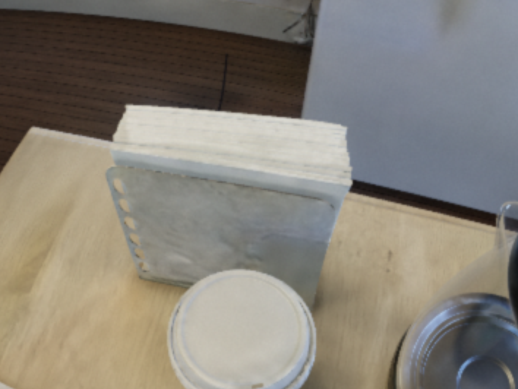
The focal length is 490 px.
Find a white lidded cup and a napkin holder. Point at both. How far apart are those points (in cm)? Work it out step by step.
White lidded cup: pixel (240, 367), depth ≈ 26.4 cm
Napkin holder: pixel (283, 224), depth ≈ 32.0 cm
Gap across the image ≈ 8.2 cm
Depth gap = 32.0 - 26.4 = 5.6 cm
Total distance = √(gap across the image² + depth gap²) = √(8.2² + 5.6²) = 9.9 cm
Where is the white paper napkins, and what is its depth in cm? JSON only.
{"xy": [196, 154], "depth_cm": 27.7}
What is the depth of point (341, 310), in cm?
42.7
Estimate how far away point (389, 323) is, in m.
0.43
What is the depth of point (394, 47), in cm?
115.9
